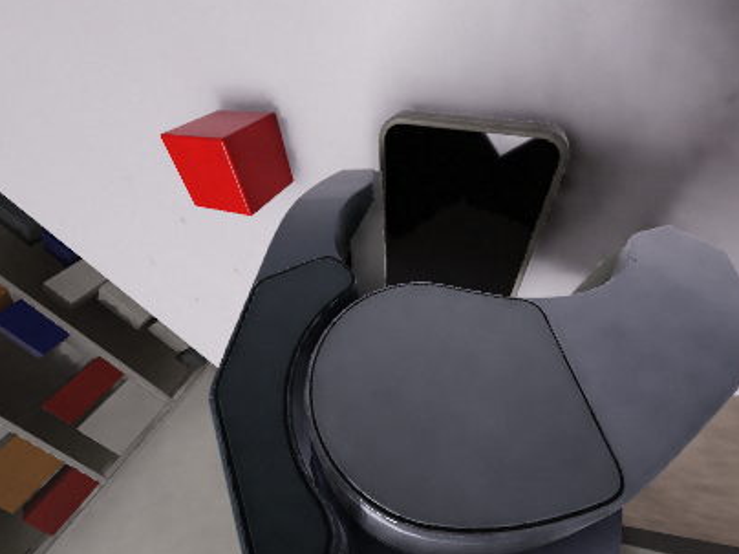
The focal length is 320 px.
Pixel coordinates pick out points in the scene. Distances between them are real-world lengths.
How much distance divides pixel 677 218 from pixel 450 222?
0.289 ft

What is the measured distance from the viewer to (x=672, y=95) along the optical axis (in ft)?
0.324

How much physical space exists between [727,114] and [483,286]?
4.26 inches

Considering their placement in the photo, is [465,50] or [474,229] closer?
[465,50]

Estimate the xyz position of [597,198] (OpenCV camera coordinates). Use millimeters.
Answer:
(95, -34, 129)

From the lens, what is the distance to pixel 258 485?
44 millimetres

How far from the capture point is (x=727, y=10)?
8.2cm

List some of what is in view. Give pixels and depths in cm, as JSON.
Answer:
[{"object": "red cube", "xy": [224, 176], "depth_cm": 15.0}]

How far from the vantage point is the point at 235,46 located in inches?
5.76

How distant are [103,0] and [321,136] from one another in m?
0.132

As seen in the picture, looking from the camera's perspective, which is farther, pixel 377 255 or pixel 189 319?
pixel 189 319

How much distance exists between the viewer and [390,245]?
0.179 metres

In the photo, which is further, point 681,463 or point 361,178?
point 681,463

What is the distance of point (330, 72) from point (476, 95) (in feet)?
0.214

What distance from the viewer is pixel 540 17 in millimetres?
98

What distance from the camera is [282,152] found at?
17.2 cm

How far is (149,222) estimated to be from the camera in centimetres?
29.1

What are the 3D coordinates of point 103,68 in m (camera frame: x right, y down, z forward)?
(-0.161, -0.128, 0.188)
